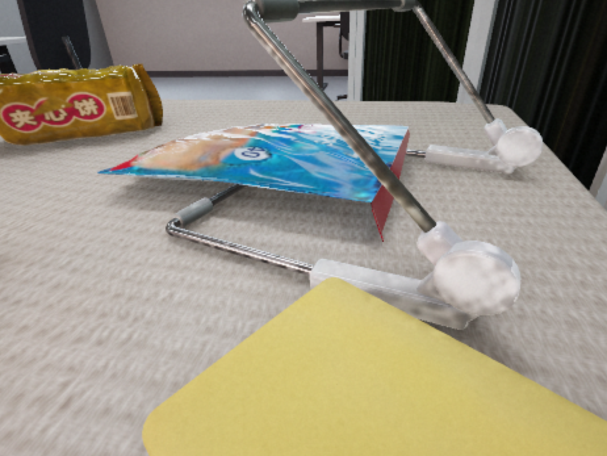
Q: Looking at this photo, what's the depth of the silver wire stand @ (492, 279) (centimeters)? Reply in plain English.
A: Around 11.1 centimeters.
Q: Let me check the distance from the gold biscuit bag @ (82, 93) to point (443, 450). Measure in centimeters. Reply in plain English.
A: It's about 37.0 centimeters.
Q: How much distance separates the camera from the blue snack bag @ (302, 158) (centimeters)? Reply in plain English.
A: About 20.4 centimeters.
Q: Say which is nearer to the lens: point (346, 293) or the gold biscuit bag @ (82, 93). Reply in plain English.
A: That's point (346, 293).
Q: Checking: how far is point (397, 166) from my camera right now (centimeters)? Reply in plain English.
A: Maybe 21.2 centimeters.
Q: closest to cam between point (0, 84) and point (329, 360)? Reply in plain English.
A: Point (329, 360) is closer to the camera.
